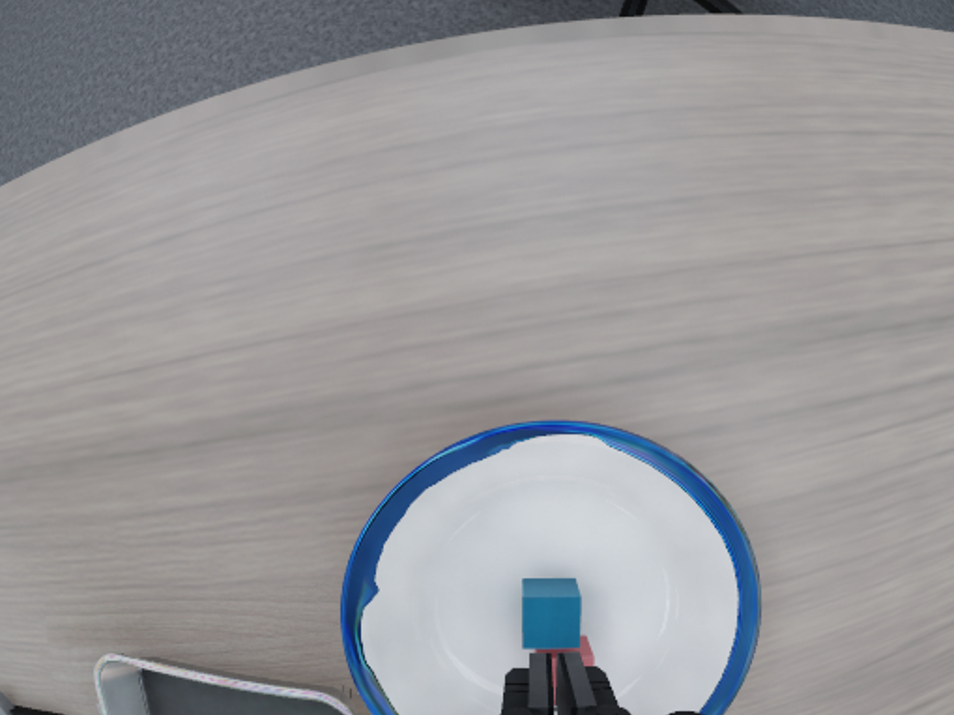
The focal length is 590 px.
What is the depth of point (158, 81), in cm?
98.2
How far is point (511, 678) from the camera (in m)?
0.15
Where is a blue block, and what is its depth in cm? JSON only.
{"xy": [563, 616], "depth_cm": 19.0}
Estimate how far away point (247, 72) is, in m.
0.98
